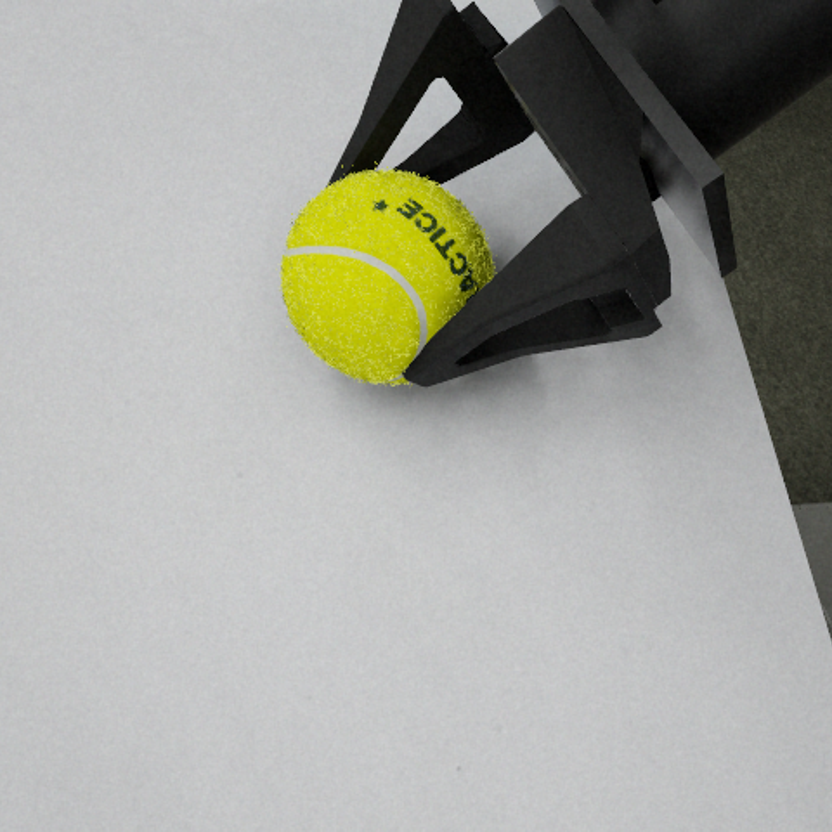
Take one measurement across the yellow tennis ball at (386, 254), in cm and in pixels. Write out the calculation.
Actual size ≈ 6.2 cm
Opposite edges: (311, 350), (440, 187)
Size in the image = √((440 − 311)² + (350 − 187)²) = 208 px
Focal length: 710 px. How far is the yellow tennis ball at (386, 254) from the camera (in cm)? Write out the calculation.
Depth = focal length × actual size ÷ size in the image = 710 × 6.2 ÷ 208 = 21.2 cm
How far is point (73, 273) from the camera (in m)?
0.246
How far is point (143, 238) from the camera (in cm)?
25.6
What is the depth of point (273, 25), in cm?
31.3
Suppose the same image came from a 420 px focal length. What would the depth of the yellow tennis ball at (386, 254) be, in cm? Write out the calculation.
Depth = focal length × actual size ÷ size in the image = 420 × 6.2 ÷ 208 = 12.5 cm
